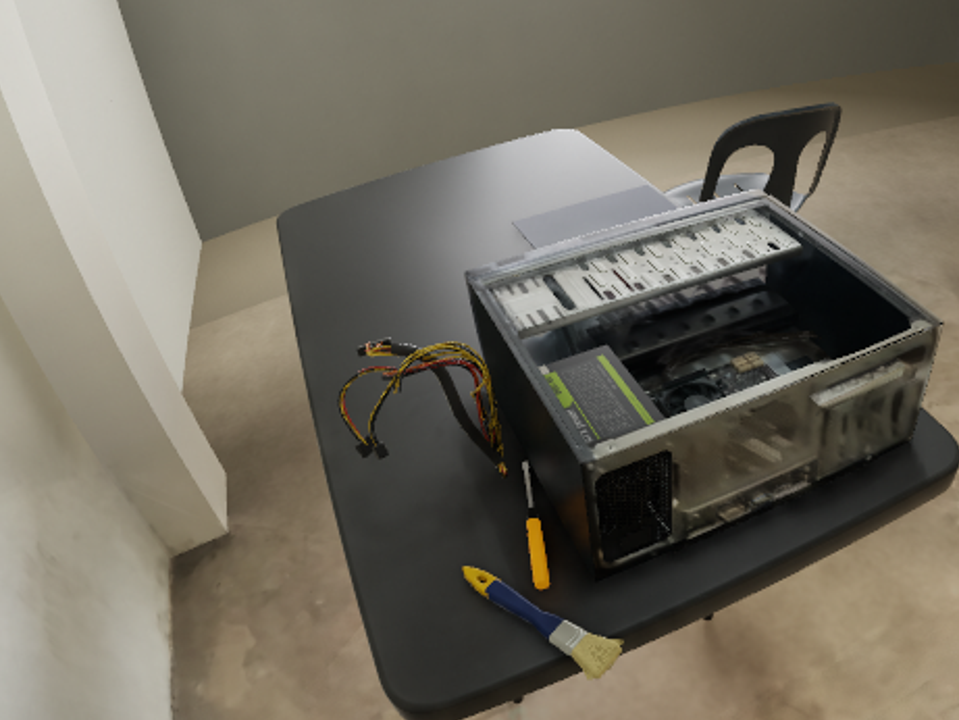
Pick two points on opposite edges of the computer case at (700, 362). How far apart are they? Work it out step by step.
True size: about 45.7 cm
Endpoints: (514, 433), (899, 287)
Apparent size = sqrt((899 - 514)^2 + (433 - 287)^2) = 412 px
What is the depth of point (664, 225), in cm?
89.3
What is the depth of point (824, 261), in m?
0.863
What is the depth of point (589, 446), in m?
0.628
